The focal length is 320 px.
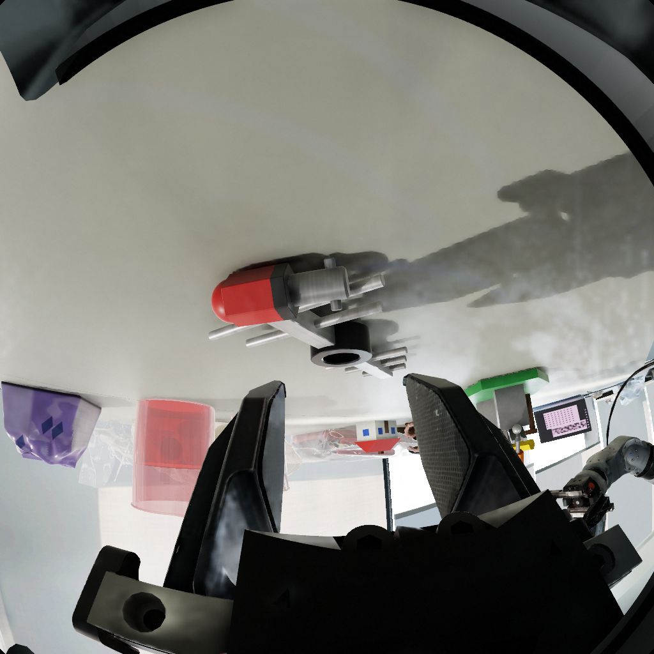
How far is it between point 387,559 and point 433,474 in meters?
0.061

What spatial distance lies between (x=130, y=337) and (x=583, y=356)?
0.356 metres

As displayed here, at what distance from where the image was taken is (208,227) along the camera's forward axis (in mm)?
71

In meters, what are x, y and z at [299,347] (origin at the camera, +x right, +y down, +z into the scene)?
(-0.013, 0.010, 0.154)

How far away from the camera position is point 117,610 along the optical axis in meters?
0.021

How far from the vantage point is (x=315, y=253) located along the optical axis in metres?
0.084

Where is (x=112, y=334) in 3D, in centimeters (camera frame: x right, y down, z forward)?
(-10.2, 0.3, 12.6)

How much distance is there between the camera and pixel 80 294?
0.299 feet

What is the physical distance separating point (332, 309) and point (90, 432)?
1.323 feet

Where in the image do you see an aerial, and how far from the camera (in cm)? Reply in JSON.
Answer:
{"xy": [345, 336], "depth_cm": 12.3}

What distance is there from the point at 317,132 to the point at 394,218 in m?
0.030

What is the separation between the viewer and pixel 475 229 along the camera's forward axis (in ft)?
0.249

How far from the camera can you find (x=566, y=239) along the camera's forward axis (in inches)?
3.04

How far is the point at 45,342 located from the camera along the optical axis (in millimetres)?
130

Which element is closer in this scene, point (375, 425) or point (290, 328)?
point (290, 328)

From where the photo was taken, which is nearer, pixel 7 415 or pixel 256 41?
pixel 256 41

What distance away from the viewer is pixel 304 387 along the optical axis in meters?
0.242

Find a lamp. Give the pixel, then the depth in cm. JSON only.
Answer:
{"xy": [287, 293], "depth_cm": 8.2}

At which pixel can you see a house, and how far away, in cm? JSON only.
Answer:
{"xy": [378, 442], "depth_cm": 50.9}

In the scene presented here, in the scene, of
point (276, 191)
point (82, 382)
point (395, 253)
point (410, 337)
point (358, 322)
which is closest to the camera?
point (276, 191)
